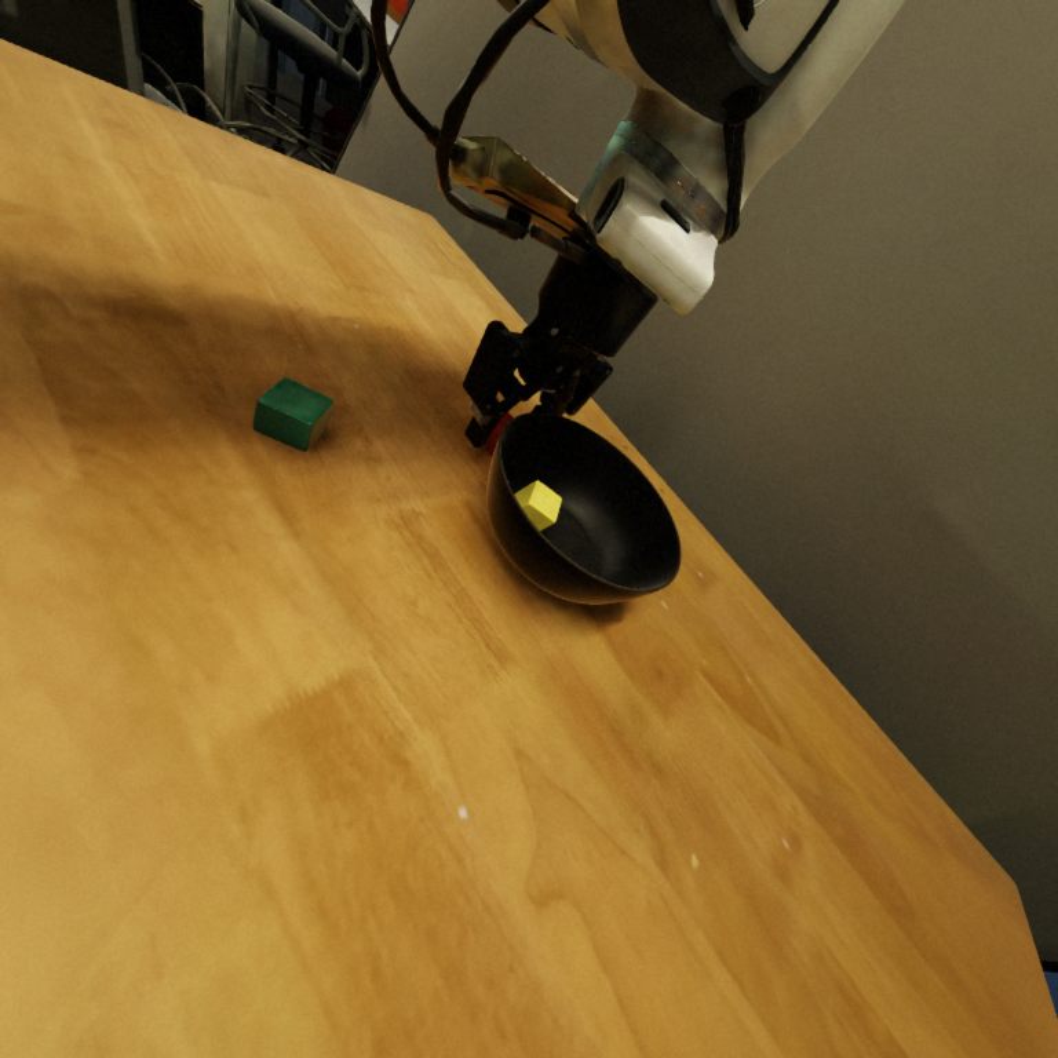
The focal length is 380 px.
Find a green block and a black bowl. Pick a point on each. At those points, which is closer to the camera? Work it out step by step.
Green block: at (292, 420), depth ≈ 24.2 cm
Black bowl: at (610, 536), depth ≈ 36.7 cm
Comparison: 24.2 < 36.7
Answer: green block
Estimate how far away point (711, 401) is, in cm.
51.9
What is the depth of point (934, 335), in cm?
39.8
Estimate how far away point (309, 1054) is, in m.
0.125
